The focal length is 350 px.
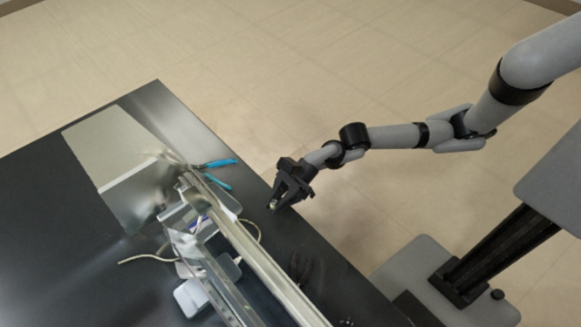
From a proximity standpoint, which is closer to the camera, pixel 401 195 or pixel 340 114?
pixel 401 195

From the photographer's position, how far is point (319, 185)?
201.4 centimetres

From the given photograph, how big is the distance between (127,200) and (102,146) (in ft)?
0.706

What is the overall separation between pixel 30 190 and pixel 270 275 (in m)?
0.732

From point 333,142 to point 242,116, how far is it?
1.583 meters

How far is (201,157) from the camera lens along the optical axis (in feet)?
3.216

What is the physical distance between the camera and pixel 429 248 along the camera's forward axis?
1593mm

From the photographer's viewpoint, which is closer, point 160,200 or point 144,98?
point 160,200

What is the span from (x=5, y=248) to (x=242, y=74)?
81.58 inches

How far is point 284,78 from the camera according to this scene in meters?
2.603

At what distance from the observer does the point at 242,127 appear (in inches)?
89.60

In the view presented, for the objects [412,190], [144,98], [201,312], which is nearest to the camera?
[201,312]

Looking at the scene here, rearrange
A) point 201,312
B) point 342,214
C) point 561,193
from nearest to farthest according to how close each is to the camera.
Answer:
point 201,312
point 561,193
point 342,214

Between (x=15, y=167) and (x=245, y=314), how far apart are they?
33.21 inches

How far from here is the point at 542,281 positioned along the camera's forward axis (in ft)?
5.690

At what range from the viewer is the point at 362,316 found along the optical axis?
2.398ft

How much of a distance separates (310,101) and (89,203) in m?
1.795

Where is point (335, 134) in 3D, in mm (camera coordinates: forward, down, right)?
(2266, -173, 263)

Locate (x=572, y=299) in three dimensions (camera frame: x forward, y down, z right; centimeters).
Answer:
(168.9, 60.2, 121.2)

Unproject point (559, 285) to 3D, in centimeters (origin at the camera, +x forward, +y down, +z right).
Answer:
(172.7, 55.4, 118.3)

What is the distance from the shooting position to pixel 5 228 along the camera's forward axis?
0.801 meters

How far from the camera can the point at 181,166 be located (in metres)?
0.791

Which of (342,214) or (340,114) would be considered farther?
(340,114)
